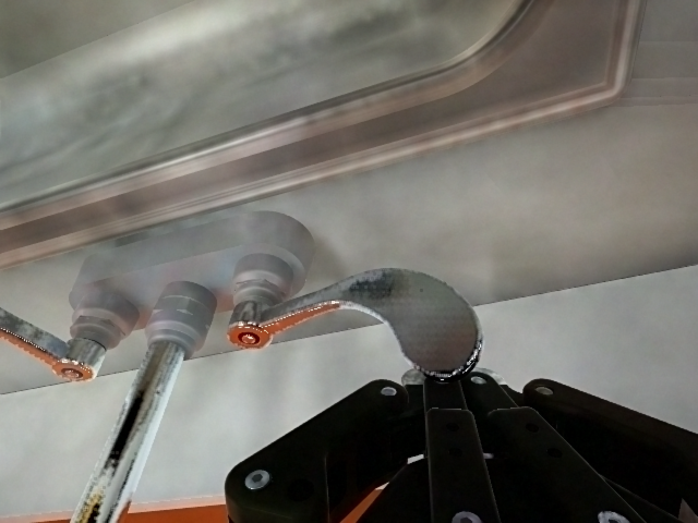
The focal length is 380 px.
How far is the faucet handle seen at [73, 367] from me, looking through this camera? That's 192 mm.
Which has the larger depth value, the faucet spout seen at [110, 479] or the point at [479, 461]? The faucet spout seen at [110, 479] is further.
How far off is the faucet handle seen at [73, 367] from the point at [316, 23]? Around 236 mm, point to point.
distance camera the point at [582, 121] Roughly 173 mm from the viewpoint.
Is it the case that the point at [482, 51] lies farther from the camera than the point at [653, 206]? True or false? False.
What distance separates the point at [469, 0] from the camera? Maybe 182 mm.
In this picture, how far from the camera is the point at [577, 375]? The camera is 211 mm from the point at [577, 375].
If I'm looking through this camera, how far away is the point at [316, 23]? 230 mm, roughly.
